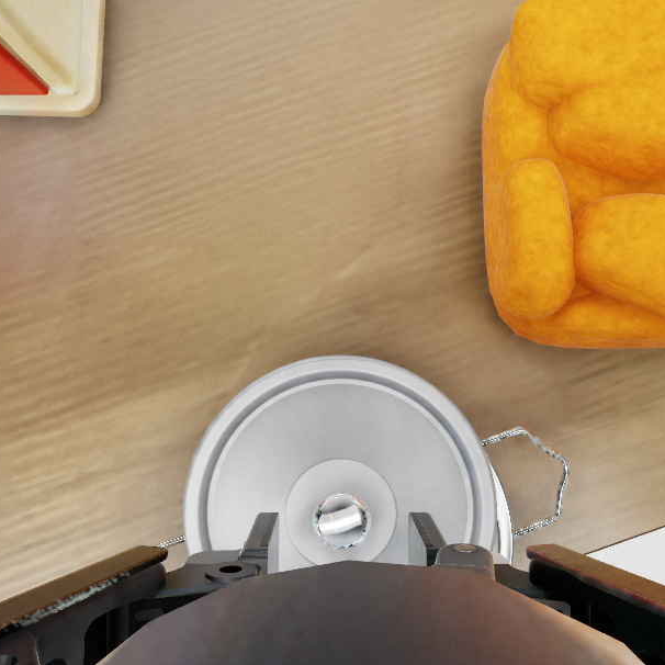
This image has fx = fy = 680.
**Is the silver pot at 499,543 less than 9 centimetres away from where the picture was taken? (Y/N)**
N

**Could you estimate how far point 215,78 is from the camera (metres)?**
0.258

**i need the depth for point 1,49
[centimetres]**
21.5

